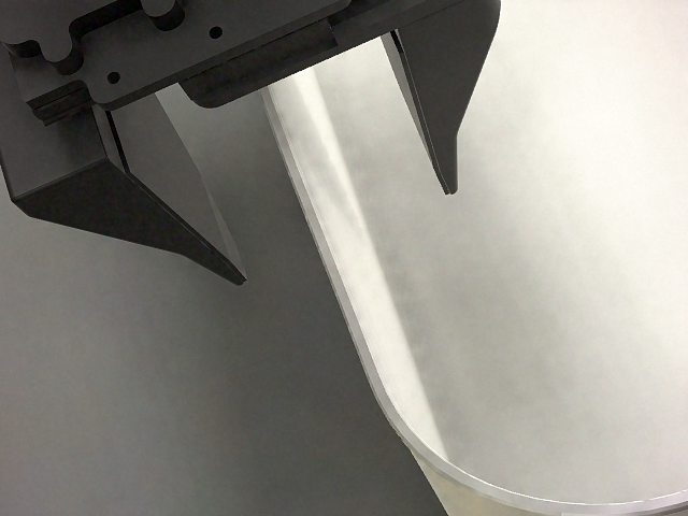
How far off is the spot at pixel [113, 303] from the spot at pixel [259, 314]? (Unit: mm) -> 40
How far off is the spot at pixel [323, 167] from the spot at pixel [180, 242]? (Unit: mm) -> 40
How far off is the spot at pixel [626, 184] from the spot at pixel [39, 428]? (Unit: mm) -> 161
